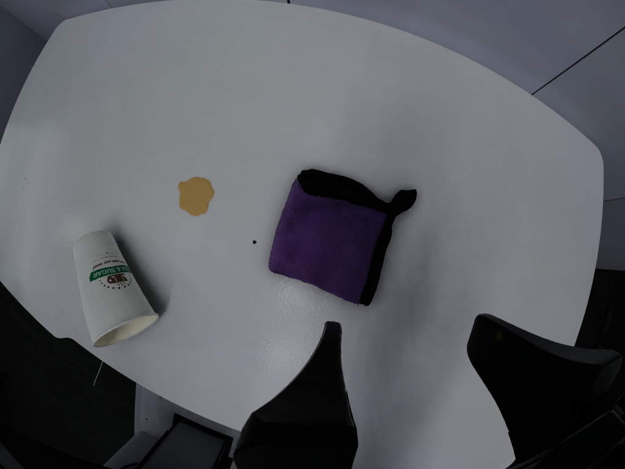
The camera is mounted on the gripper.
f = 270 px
vertical gripper-frame offset to the purple rag near 333,232 in cm? Answer: up 0.7 centimeters
vertical gripper-frame offset to point 459,133 in cm? Answer: up 11.9 centimeters
vertical gripper-frame offset to point 457,364 in cm? Answer: down 15.1 centimeters
Would moving the gripper 38 centimeters in its pointing direction leave it still before the purple rag near 333,232? Answer yes or no. Answer: no
What depth would a depth sensor at the camera report for point 457,364 in cm? Answer: 27.5 centimeters
How much more forward travel do the fingers need to be level with the white paper cup near 117,313 in cm? Answer: 8.6 centimeters
How far away from the fingertips is point 445,294 in cm? Answer: 19.9 centimeters
Determine if the end effector, advanced 10 centimeters along its pointing direction, would still be short of point 459,133. Answer yes or no. Answer: yes
